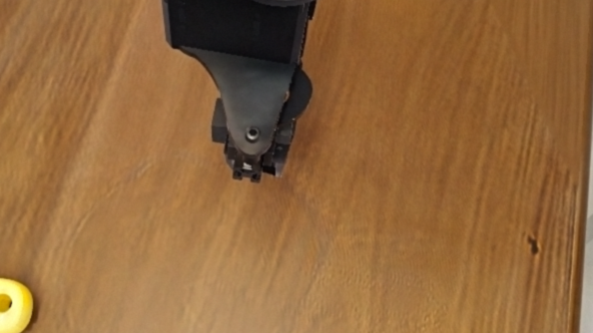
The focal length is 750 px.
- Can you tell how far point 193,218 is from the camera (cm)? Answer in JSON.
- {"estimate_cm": 37.3}
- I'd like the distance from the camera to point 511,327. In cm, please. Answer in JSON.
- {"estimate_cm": 35.7}
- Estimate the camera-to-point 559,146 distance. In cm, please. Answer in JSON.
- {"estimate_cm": 39.8}
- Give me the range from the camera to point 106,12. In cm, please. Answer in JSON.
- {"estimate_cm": 42.1}
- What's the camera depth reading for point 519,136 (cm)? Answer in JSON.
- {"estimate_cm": 39.9}
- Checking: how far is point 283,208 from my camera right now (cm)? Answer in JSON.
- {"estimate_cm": 37.7}
